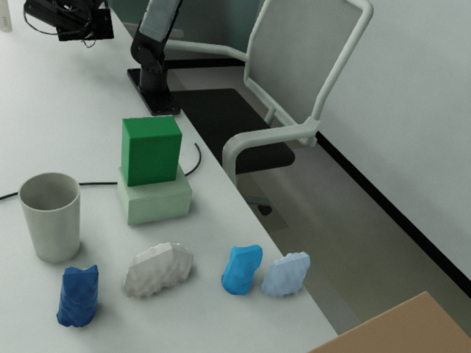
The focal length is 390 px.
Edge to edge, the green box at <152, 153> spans 3.6 inches.
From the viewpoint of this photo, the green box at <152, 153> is 22.7 inches away.
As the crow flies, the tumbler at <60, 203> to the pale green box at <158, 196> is 5.5 inches.
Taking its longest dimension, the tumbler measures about 5.1 inches.
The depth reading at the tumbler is 21.8 inches.
